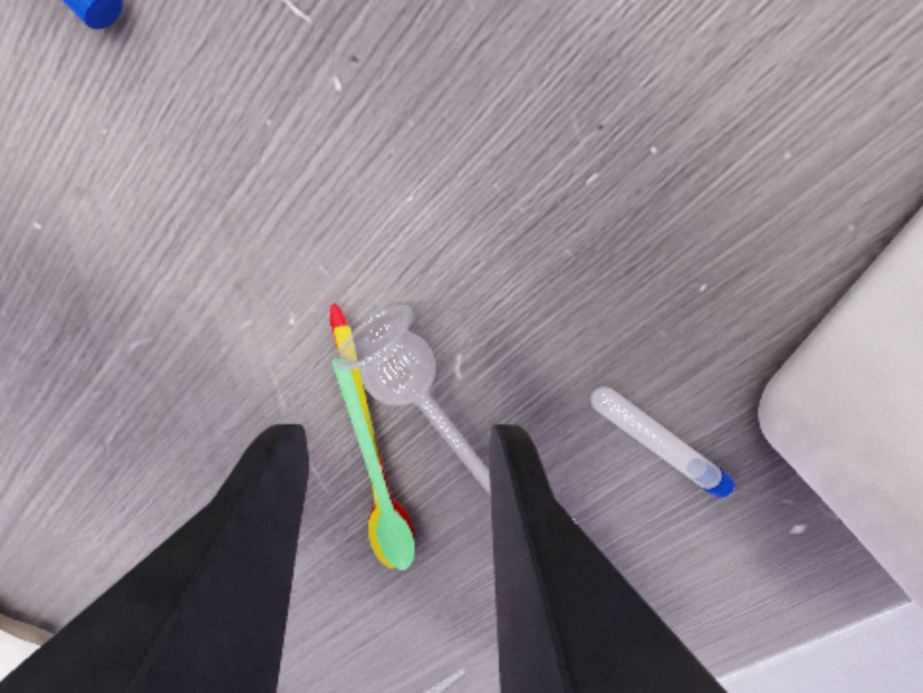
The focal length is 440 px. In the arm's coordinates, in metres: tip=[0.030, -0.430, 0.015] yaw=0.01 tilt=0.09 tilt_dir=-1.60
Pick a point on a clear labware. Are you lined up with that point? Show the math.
Clear labware: pixel (382, 342)
Where the gripper would land: (417, 347)
Offset right in the image ≈ -0.015 m
Offset up in the image ≈ -0.005 m
Image right, in the arm's axes = (cos(yaw), sin(yaw)) = (cos(0.01), sin(0.01)) = (1.000, 0.010)
Image up, in the arm's axes = (-sin(yaw), cos(yaw)) = (-0.010, 1.000)
Move = offset right * image right + offset up * image up = -0.015 * (1.000, 0.010) + (-0.005) * (-0.010, 1.000) = (-0.015, -0.005) m
New position = tip + move = (0.030, -0.430) + (-0.015, -0.005) = (0.015, -0.435) m
Length of the move = sqrt((-0.015)^2 + (-0.005)^2) = 0.016 m
Lined up (within 0.02 m)? 0.016 < 0.02, so yes
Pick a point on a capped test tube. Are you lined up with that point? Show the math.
Capped test tube: pixel (705, 473)
Where the gripper would land: (417, 347)
Offset right in the image ≈ 0.130 m
Offset up in the image ≈ -0.068 m
Image right, in the arm's axes = (cos(yaw), sin(yaw)) = (cos(0.01), sin(0.01)) = (1.000, 0.010)
Image up, in the arm's axes = (-sin(yaw), cos(yaw)) = (-0.010, 1.000)
Move = offset right * image right + offset up * image up = 0.130 * (1.000, 0.010) + (-0.068) * (-0.010, 1.000) = (0.131, -0.067) m
New position = tip + move = (0.030, -0.430) + (0.131, -0.067) = (0.161, -0.497) m
Length of the move = sqrt(0.131^2 + (-0.067)^2) = 0.147 m
Lined up (within 0.02 m)? 0.147 >= 0.02, so no
